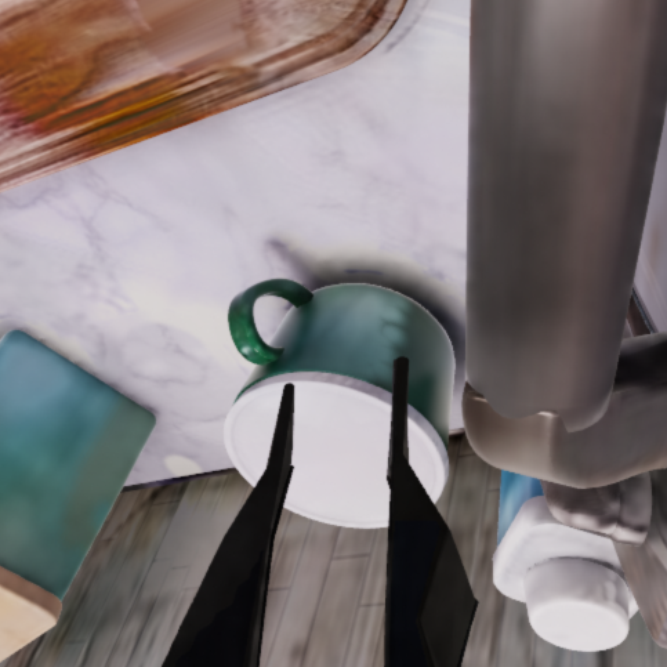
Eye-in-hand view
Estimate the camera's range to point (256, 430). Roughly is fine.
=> About 42 cm.
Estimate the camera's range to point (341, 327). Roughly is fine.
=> About 42 cm.
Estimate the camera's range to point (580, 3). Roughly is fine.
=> About 11 cm.
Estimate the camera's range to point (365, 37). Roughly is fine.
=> About 34 cm.
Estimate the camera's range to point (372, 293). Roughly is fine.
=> About 44 cm.
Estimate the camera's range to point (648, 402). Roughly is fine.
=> About 17 cm.
